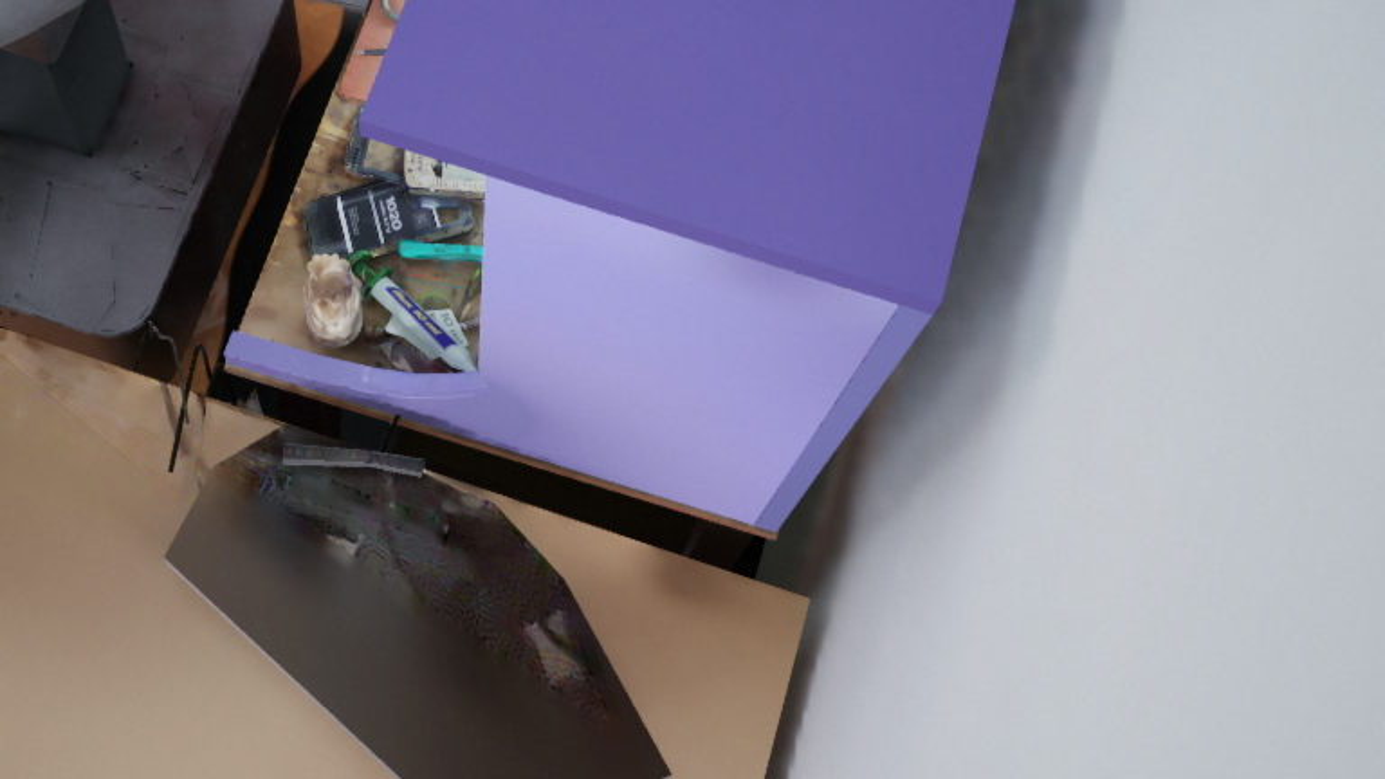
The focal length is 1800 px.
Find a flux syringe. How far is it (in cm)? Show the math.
Position in the image: (458, 361)
Edge pixels: (351, 256), (457, 369)
Span in the image = sqrt((457 - 351)^2 + (369 - 256)^2) = 155 px
Actual span ≈ 12.2 cm
Depth = focal length * actual span / span in the image = 1800 * 12.2 / 155 = 141.7 cm
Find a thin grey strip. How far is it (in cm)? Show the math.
Position in the image: (397, 462)
Edge pixels: (283, 453), (423, 466)
Span in the image = sqrt((423 - 283)^2 + (466 - 453)^2) = 141 px
Actual span ≈ 10.3 cm
Depth = focal length * actual span / span in the image = 1800 * 10.3 / 141 = 131.5 cm
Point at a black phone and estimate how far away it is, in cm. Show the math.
Position in the image: (385, 211)
Edge pixels: (308, 237), (457, 198)
Span in the image = sqrt((457 - 308)^2 + (237 - 198)^2) = 154 px
Actual span ≈ 12.3 cm
Depth = focal length * actual span / span in the image = 1800 * 12.3 / 154 = 143.8 cm
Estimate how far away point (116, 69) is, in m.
1.913
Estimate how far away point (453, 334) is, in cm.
142.8
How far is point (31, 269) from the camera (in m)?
1.870
